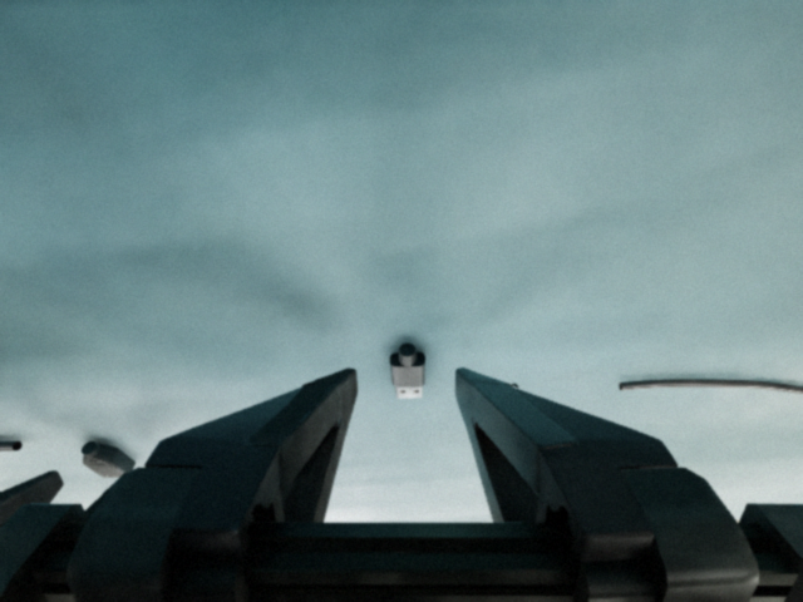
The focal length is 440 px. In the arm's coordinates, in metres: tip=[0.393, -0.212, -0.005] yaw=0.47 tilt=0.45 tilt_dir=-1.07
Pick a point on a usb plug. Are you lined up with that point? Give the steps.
Usb plug: at (412, 370)
Where the gripper would land: (406, 339)
Error right in the picture ≈ 0.002 m
Error up in the picture ≈ -0.011 m
Picture right, in the arm's axes = (cos(yaw), sin(yaw)) = (cos(0.47), sin(0.47)) = (0.892, 0.453)
Picture up, in the arm's axes = (-sin(yaw), cos(yaw)) = (-0.453, 0.892)
Move = error right × picture right + error up × picture up = 0.002 × (0.892, 0.453) + (-0.011) × (-0.453, 0.892) = (0.007, -0.009) m
Goal = tip + move = (0.393, -0.212) + (0.007, -0.009) = (0.400, -0.221) m
Length of the move = √(0.007² + (-0.009)²) = 0.011 m
Lined up (within 0.02 m)? 0.011 < 0.02, so yes
